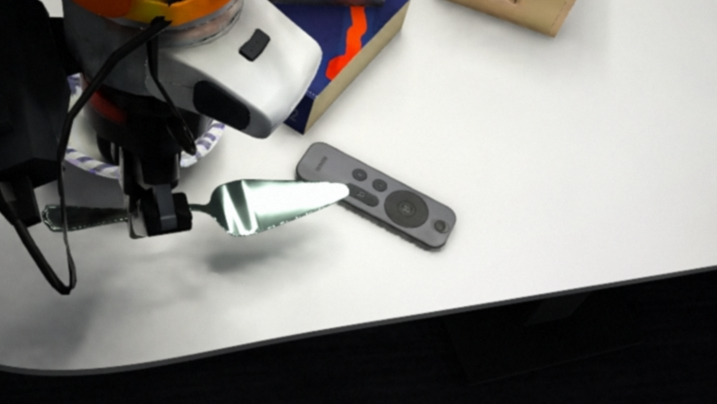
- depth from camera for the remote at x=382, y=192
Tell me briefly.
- Roughly 71.0 cm.
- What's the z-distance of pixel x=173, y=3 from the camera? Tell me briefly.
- Somewhere near 37.0 cm.
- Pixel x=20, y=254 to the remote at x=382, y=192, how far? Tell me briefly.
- It's about 28.9 cm.
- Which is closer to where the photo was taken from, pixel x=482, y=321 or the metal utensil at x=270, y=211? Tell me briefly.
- The metal utensil at x=270, y=211, by the look of it.
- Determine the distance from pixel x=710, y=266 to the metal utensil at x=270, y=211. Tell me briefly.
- The distance is about 41.6 cm.
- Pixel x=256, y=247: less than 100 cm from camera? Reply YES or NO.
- YES
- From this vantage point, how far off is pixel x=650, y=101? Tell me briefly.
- 87.6 cm or so.
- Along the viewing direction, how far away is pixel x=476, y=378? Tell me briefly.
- Maybe 149.9 cm.
